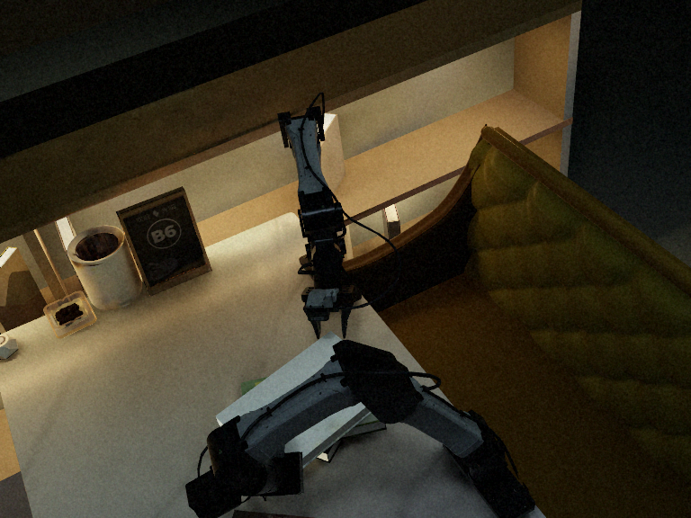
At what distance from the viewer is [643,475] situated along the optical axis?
1.756 m

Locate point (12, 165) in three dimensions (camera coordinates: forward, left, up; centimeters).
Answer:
(167.9, 69.7, 19.5)

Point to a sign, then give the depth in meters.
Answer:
(170,213), 1.843 meters

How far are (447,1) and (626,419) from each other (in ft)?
3.581

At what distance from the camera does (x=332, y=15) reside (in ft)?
6.443

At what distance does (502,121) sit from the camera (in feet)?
8.189

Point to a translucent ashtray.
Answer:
(68, 319)

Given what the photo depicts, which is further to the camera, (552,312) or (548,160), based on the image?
(548,160)

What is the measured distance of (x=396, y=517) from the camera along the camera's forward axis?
56.01 inches

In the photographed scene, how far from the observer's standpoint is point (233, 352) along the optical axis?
176.0 centimetres

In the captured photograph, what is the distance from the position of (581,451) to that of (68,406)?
1134 mm

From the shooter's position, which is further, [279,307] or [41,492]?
[279,307]

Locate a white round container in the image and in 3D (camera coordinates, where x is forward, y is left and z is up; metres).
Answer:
(97, 251), at (1.920, 0.593, 0.018)

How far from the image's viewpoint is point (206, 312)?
1.861 m

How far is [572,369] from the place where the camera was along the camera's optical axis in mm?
1961

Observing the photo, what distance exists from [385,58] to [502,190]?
0.441 meters

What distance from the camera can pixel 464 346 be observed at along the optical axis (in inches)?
82.06

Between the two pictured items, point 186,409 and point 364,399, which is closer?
point 364,399

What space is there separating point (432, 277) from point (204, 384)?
2.624 ft

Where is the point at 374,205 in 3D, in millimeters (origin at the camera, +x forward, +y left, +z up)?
(2266, -83, 151)
